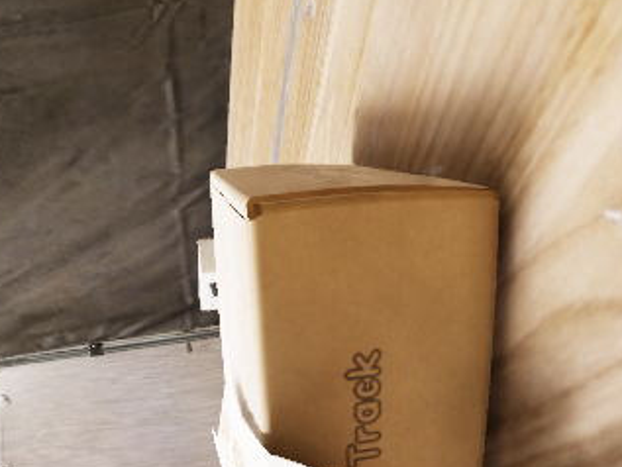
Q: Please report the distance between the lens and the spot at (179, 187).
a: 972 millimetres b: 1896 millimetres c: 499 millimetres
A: a: 972 millimetres
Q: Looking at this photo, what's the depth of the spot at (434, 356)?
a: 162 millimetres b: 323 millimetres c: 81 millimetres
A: a: 162 millimetres
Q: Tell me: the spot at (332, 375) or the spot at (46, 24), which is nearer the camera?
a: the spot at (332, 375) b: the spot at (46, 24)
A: a: the spot at (332, 375)
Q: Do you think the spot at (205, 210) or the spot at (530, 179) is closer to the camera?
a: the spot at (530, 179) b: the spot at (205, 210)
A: a: the spot at (530, 179)
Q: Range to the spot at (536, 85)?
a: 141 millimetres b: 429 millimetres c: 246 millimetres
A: a: 141 millimetres
